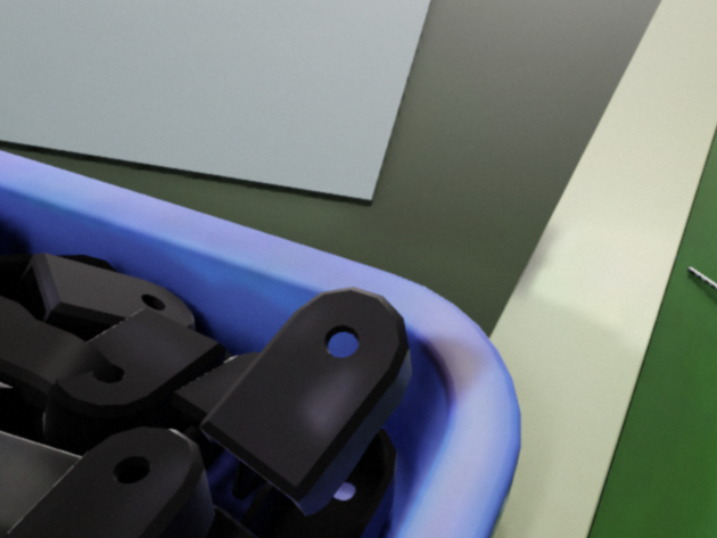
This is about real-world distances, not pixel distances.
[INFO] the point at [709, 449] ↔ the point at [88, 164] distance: 25 centimeters
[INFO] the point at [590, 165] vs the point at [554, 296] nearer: the point at [554, 296]
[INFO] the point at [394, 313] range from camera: 19 centimeters
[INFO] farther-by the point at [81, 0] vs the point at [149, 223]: 20 centimeters
